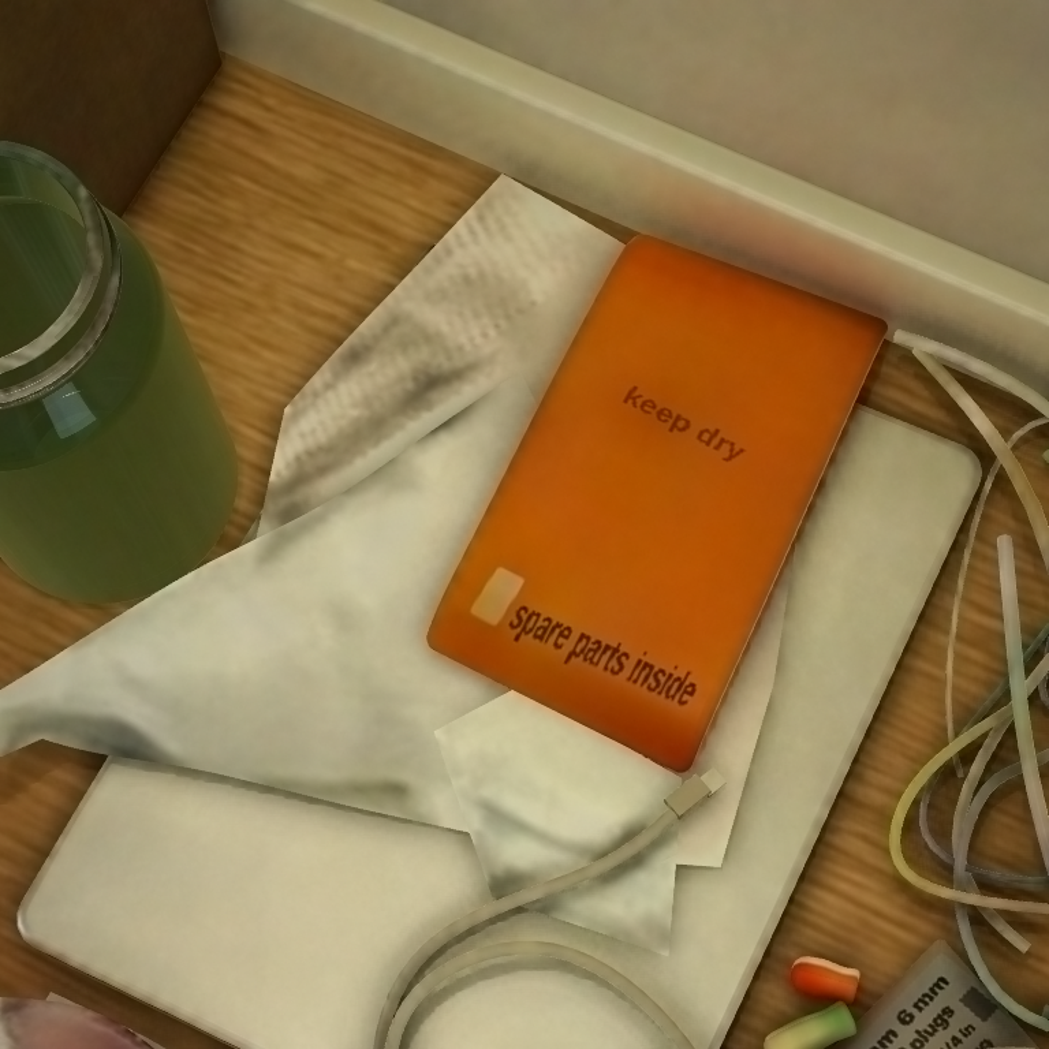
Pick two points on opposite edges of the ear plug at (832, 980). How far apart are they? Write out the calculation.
Physical size: about 2.1 cm
Endpoints: (791, 970), (857, 987)
Apparent size = sqrt((857 - 791)^2 + (987 - 970)^2) = 68 px
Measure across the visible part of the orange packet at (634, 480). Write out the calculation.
Physical size: about 9.6 cm
Endpoints: (525, 431), (789, 549)
Apparent size = sqrt((789 - 525)^2 + (549 - 431)^2) = 289 px
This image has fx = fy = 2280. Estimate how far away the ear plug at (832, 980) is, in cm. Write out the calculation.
Distance from the camera = focal length * physical size / apparent size = 2280 * 2.1 / 68 = 70.4 cm
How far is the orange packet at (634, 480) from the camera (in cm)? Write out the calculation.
Distance from the camera = focal length * physical size / apparent size = 2280 * 9.6 / 289 = 75.7 cm
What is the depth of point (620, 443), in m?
0.76
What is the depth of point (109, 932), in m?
0.72
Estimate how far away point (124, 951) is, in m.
0.71
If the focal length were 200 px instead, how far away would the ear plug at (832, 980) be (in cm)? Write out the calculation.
Distance from the camera = focal length * physical size / apparent size = 200 * 2.1 / 68 = 6.2 cm
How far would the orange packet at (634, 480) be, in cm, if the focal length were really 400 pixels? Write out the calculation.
Distance from the camera = focal length * physical size / apparent size = 400 * 9.6 / 289 = 13.3 cm
